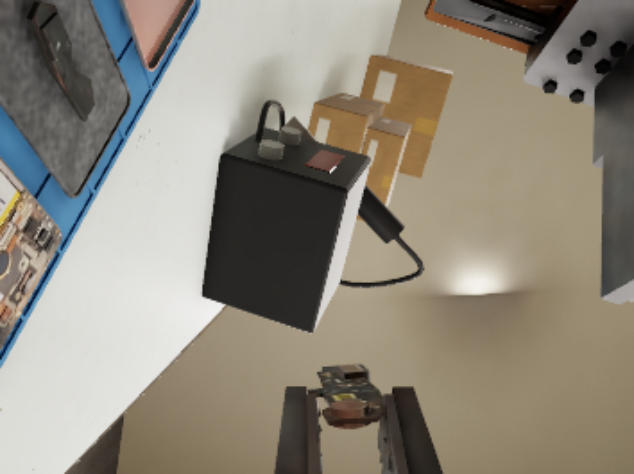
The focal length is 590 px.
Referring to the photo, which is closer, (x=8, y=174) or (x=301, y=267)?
(x=8, y=174)

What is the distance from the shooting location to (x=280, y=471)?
0.341ft

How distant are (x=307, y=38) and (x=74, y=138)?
1.669 ft

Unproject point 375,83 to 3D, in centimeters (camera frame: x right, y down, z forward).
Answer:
(13.6, -36.2, 141.5)

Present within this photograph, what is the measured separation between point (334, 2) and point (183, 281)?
0.501 meters

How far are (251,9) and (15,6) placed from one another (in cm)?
31.4

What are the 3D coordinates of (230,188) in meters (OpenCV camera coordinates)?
(-0.082, -0.045, 0.553)

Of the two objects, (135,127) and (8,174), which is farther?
(135,127)

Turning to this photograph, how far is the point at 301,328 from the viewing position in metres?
0.591

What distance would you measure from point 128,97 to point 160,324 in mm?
242

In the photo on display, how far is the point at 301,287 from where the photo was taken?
573 millimetres

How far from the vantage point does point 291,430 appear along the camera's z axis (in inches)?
4.43

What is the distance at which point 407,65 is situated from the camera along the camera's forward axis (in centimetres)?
139.0

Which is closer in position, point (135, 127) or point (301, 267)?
point (135, 127)

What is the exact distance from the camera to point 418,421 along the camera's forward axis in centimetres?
11.5

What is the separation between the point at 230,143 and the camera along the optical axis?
22.42 inches

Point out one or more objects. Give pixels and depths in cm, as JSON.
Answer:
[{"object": "hot air station", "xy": [273, 188], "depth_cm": 54.2}, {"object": "small circuit board", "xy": [351, 394], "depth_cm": 13.2}]

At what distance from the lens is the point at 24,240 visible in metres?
0.273
